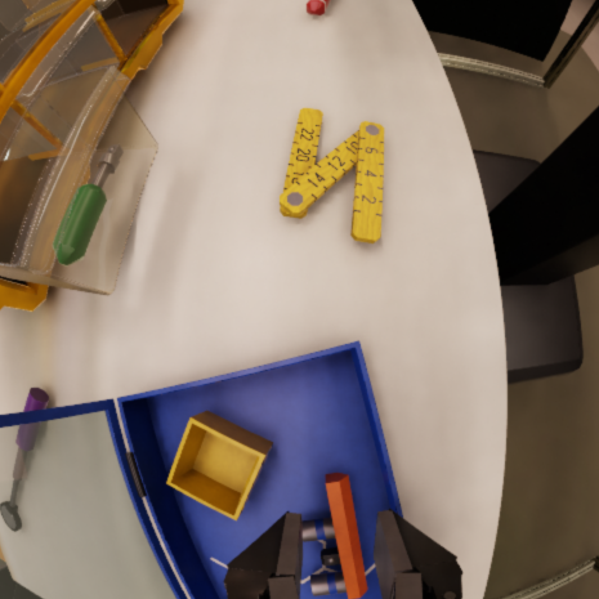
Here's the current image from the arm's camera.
the surface at x=425, y=7 depth (from camera) - 35.3 inches
the surface at x=258, y=329 depth from viewpoint - 7.8 inches
nearer the camera, the bar located at x=345, y=539 or the bin located at x=211, y=447 - the bar
the ruler located at x=367, y=226 camera distance - 7.5 inches
distance from camera to the surface at x=445, y=23 - 37.8 inches
